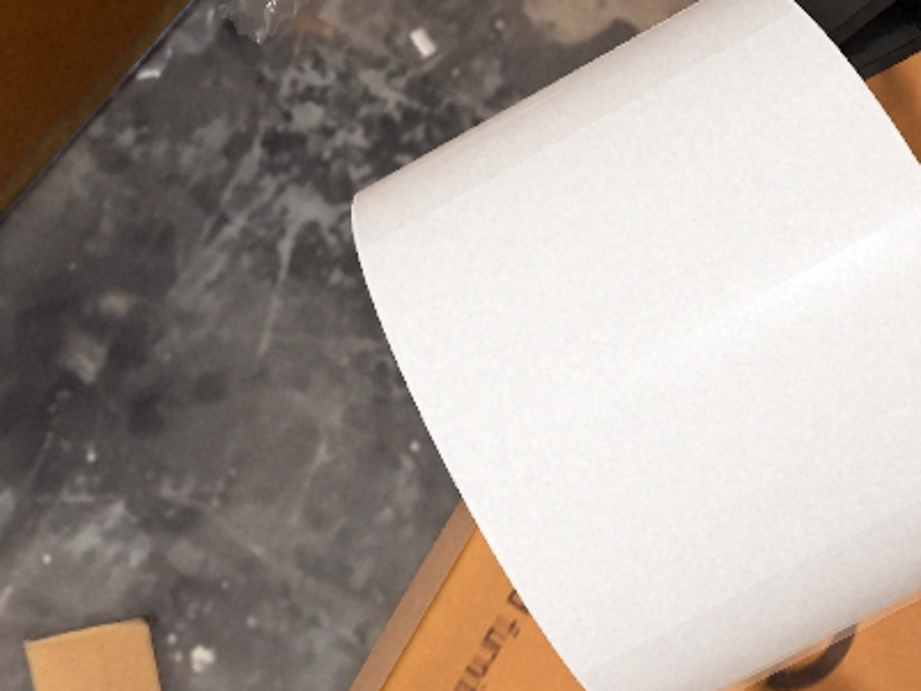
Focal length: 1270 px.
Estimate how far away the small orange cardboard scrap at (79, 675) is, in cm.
117.9
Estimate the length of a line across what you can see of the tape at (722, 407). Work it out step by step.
True span ≈ 9.5 cm
Edges: (554, 82), (858, 631)
Span in the image = √((858 − 554)² + (631 − 82)²) = 628 px
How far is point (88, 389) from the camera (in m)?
1.162
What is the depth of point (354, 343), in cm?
113.8
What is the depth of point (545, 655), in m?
0.375
